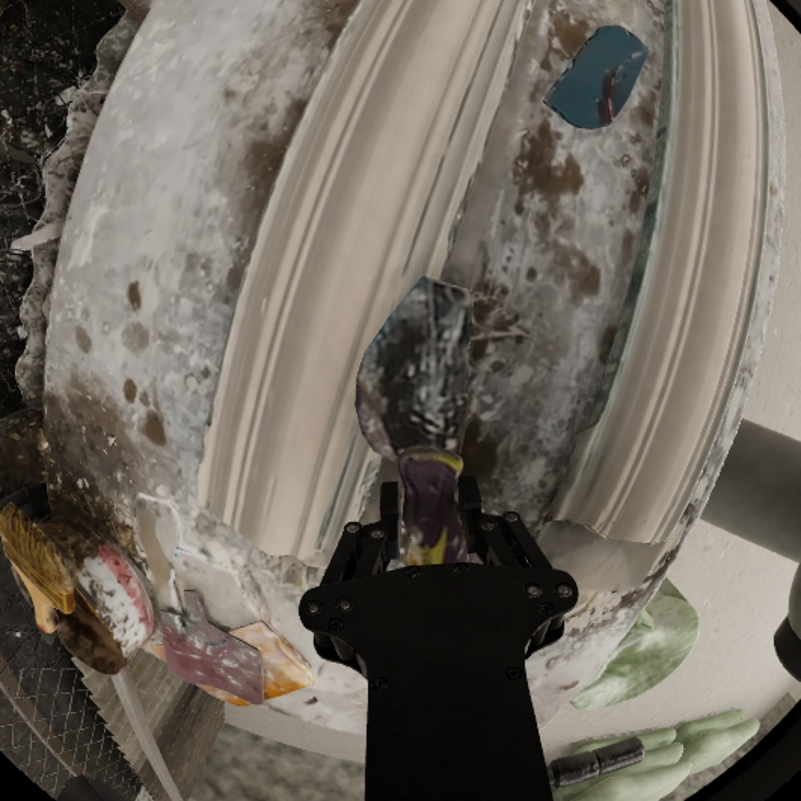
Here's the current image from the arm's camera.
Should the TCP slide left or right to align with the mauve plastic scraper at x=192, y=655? left
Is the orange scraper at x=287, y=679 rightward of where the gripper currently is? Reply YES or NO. NO
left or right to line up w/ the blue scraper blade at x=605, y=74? right
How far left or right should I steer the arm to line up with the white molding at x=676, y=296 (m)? 0.15 right
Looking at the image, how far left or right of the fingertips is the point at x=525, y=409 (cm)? 6 right
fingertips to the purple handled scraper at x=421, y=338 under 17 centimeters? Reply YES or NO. YES
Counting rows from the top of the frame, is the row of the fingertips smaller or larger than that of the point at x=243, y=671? smaller
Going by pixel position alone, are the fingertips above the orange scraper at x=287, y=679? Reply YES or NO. YES
